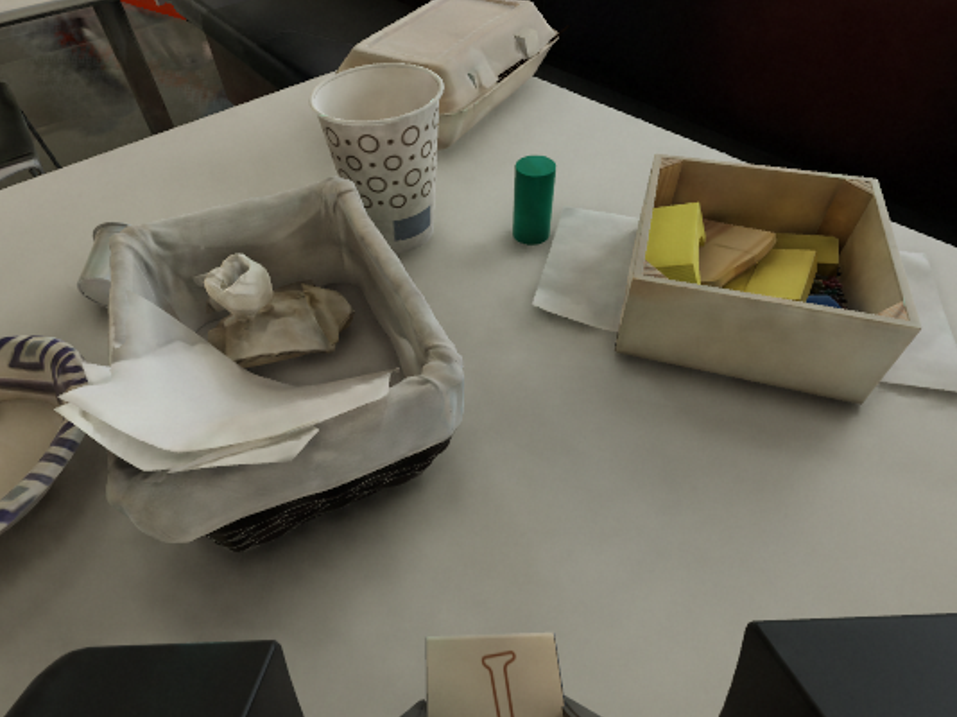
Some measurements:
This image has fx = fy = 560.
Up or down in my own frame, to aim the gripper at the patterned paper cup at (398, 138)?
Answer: For pointing at the patterned paper cup at (398, 138), the required vertical shift in the tool frame is up.
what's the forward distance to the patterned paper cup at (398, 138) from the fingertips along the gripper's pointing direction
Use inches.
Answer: Close to 10.3 in.
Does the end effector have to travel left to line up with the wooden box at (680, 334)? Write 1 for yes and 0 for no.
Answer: 0
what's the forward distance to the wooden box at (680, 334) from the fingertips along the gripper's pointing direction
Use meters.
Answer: 0.199 m.
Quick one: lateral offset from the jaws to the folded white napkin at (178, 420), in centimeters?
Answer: Should be 11.4 cm to the left.
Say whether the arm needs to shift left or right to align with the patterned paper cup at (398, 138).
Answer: Going by the photo, left.
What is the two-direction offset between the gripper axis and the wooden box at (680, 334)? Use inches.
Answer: You'd move 4.8 in to the right and 1.3 in up.
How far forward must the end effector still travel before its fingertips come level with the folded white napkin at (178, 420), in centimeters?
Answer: Approx. 9.1 cm.
